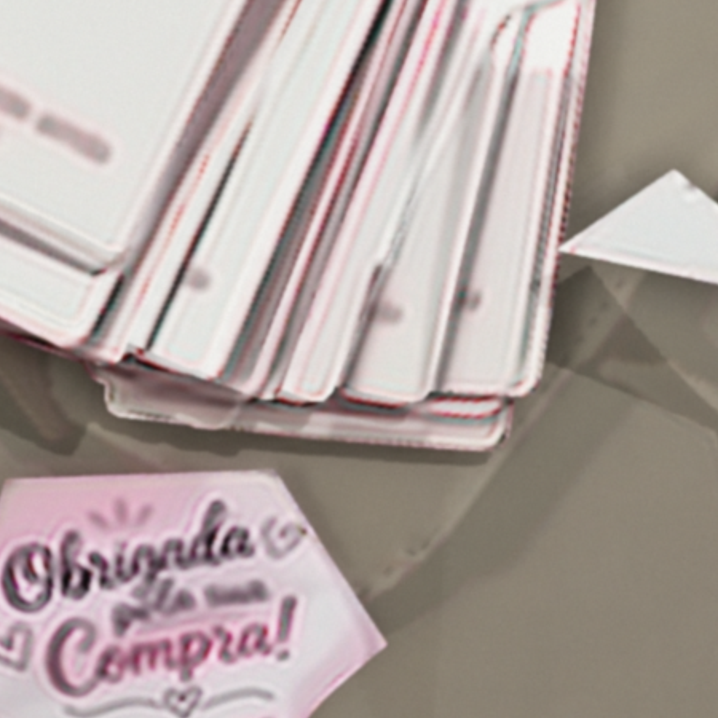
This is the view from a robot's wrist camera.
(1) Please give distance of point (128, 425) from point (126, 225). Give it in cm. Number only.
Solution: 2.5
(2) Please report the distance between the lens and point (532, 418). Give it in cm. Number only.
Solution: 10.5
(3) Tell me the distance from the camera to point (126, 225). Give it in cm. Number only.
Solution: 8.4
(4) Estimate how far from the lens point (55, 452) is. Give it in cm. Number only.
Solution: 9.8
(5) Determine whether point (128, 425) is positioned at a distance of less than 5 centimeters from the camera. (yes/no)
Solution: no
(6) Distance, point (532, 418) to point (118, 310) in cm? Number only.
Solution: 4.7
